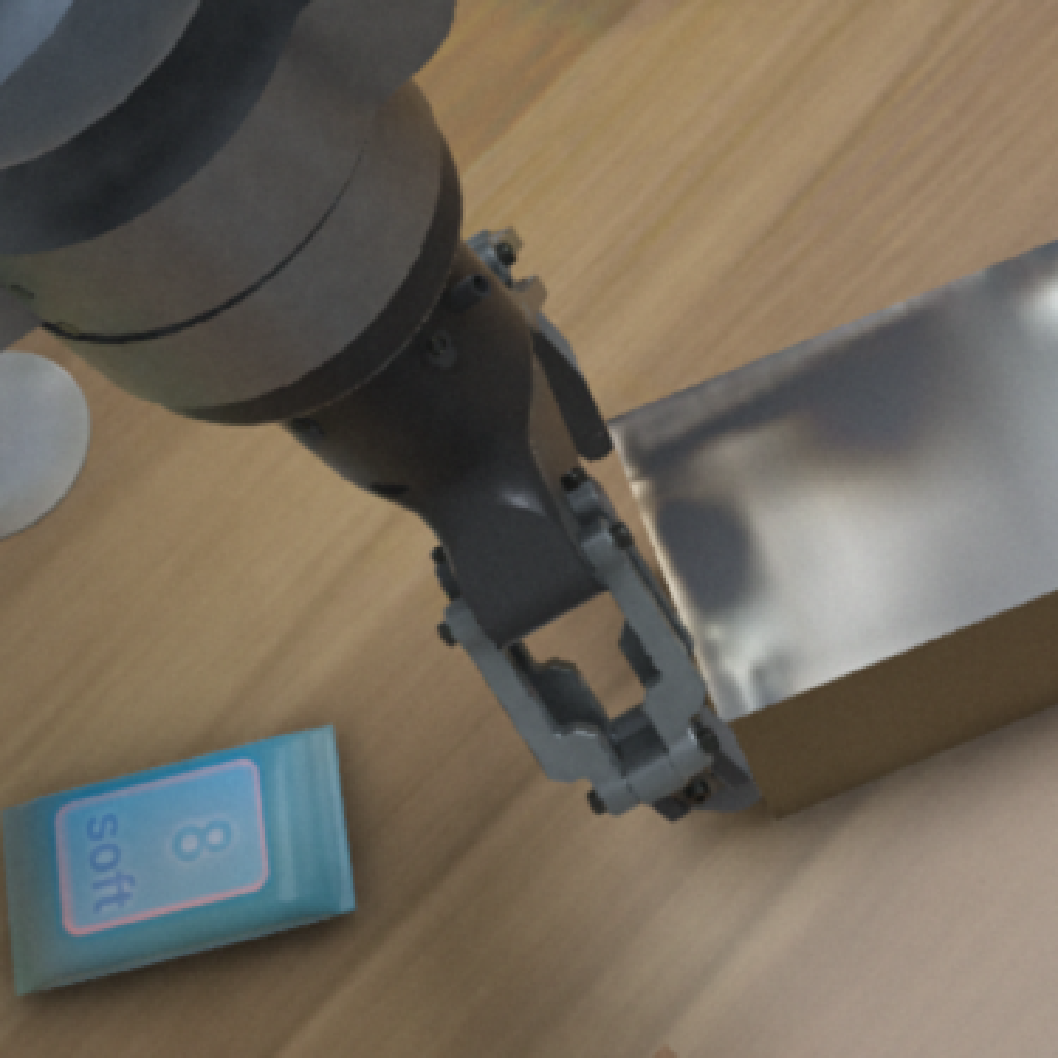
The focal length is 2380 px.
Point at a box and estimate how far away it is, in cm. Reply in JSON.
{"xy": [859, 537], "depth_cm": 63.3}
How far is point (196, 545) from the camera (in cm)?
76.0
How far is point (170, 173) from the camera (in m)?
0.355
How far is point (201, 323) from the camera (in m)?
0.377
